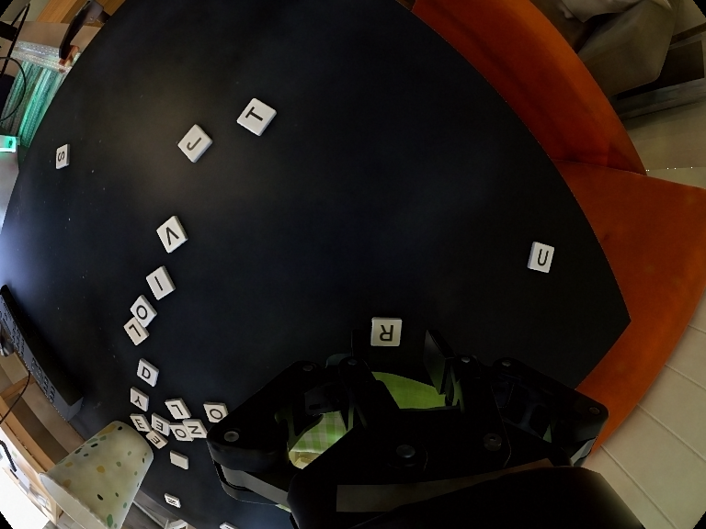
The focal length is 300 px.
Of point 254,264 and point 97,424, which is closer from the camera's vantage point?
point 254,264

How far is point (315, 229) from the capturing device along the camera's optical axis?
0.175m

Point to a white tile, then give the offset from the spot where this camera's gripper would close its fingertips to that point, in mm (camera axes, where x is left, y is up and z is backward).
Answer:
(381,335), offset (6, 2, -16)

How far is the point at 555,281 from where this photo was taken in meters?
0.184

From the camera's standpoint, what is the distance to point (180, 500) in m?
0.228

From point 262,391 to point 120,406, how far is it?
0.786 ft

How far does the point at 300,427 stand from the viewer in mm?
106

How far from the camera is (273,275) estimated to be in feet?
0.591

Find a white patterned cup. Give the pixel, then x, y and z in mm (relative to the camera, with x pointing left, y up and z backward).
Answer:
(119, 458), at (209, -173, -165)

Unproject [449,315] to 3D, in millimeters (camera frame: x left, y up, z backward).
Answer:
(-64, -34, -187)

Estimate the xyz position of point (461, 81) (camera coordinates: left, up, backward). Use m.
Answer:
(-0.071, 0.119, -0.159)

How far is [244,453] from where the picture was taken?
0.065 meters

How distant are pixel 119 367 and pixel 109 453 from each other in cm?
8.4

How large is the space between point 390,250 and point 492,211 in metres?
0.072

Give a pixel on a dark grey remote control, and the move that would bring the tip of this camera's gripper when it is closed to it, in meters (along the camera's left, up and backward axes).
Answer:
[38, 361], offset (0.356, -0.056, -0.005)

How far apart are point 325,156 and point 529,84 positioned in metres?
0.594

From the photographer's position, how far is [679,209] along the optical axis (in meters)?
0.276

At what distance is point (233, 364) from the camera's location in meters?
0.192

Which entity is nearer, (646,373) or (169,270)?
(169,270)

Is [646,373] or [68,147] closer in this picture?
[68,147]
